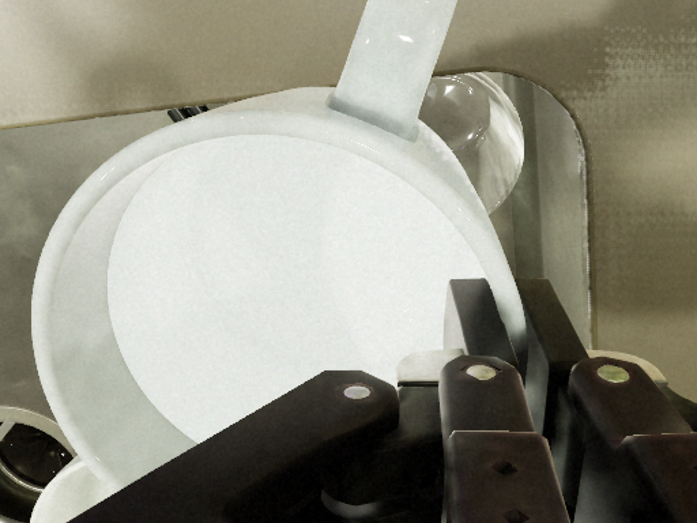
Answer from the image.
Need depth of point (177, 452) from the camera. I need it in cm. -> 18.5
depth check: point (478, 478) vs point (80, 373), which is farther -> point (80, 373)
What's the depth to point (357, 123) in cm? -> 14.5
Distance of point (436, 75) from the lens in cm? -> 26.9
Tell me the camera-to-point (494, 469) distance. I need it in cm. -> 9.6
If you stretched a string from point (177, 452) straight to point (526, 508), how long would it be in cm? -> 11.2
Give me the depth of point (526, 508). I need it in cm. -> 8.8
